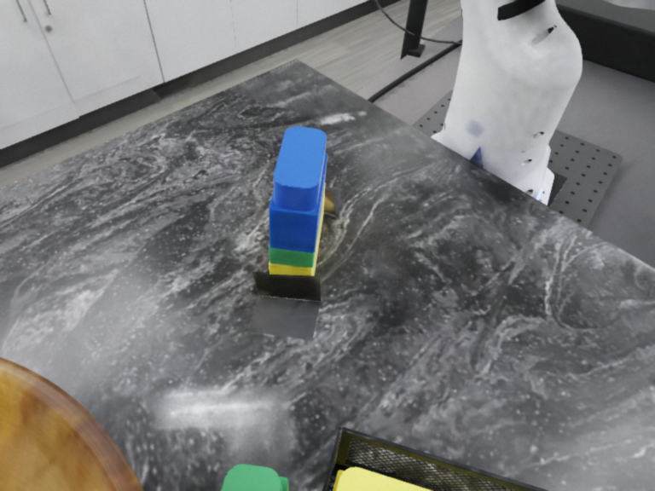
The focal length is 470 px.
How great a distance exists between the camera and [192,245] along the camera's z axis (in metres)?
0.398

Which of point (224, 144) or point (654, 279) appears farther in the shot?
point (224, 144)

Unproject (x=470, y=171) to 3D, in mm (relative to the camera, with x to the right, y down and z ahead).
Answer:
(144, -74, 474)

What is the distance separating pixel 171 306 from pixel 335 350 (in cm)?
12.9

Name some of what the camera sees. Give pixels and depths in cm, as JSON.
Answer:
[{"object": "blue block", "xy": [308, 168], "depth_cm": 29.3}, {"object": "black mesh basket", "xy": [343, 434], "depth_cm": 24.7}, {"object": "green block", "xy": [279, 257], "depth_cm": 33.2}]

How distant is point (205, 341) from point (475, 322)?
0.203 meters

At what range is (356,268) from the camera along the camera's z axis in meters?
0.390

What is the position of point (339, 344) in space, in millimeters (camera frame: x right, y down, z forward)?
(9, 73, 344)

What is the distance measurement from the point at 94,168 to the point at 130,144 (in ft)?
0.148

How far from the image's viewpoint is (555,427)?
0.311 m

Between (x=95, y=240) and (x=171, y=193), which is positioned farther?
(x=171, y=193)

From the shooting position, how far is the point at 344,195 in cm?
44.5

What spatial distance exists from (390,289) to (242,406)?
0.144 metres

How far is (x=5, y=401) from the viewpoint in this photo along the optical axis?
9.00 inches

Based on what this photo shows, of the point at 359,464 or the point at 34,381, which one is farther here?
the point at 359,464

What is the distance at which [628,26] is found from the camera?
89.2 centimetres

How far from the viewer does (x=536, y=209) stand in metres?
0.443

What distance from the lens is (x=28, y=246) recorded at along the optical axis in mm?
390
